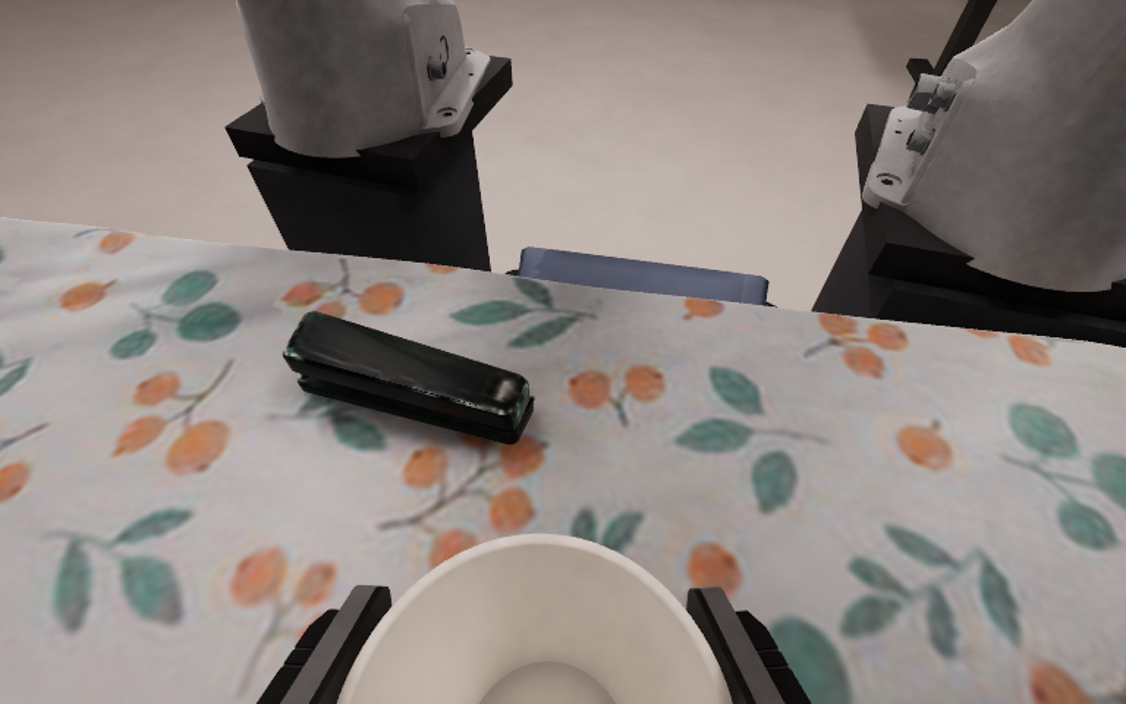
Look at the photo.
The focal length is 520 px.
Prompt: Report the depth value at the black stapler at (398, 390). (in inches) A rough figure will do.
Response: approx. 9 inches

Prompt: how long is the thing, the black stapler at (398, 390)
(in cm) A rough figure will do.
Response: approx. 12 centimetres

